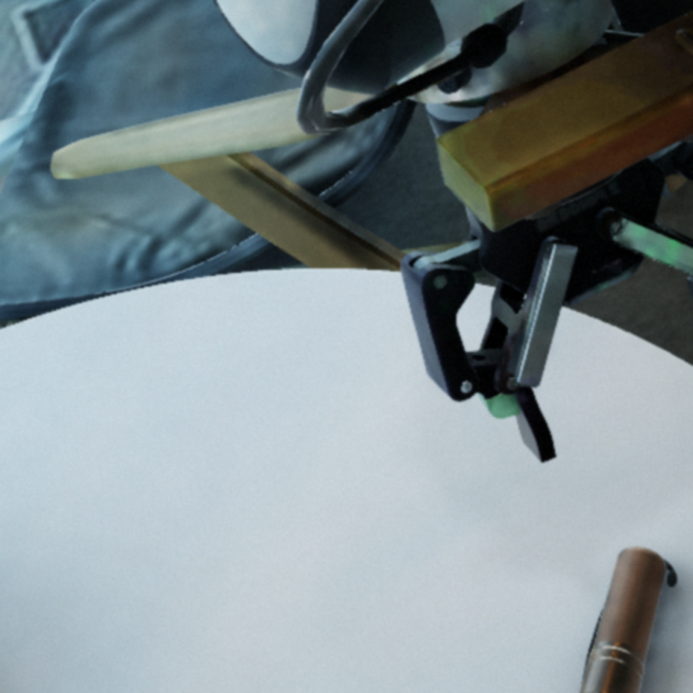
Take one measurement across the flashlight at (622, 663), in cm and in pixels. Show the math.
True size ≈ 2.7 cm
Opposite edges: (588, 653), (644, 671)
Apparent size = √((644 − 588)² + (671 − 653)²) = 59 px
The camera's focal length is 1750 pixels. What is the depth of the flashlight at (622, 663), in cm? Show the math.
Distance = focal length × true size ÷ apparent size = 1750 × 2.7 ÷ 59 = 80.1 cm
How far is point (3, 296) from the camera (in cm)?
205.2
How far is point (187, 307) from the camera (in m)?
1.241
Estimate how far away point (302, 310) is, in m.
1.186
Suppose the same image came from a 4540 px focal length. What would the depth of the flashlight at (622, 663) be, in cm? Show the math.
Distance = focal length × true size ÷ apparent size = 4540 × 2.7 ÷ 59 = 207.8 cm
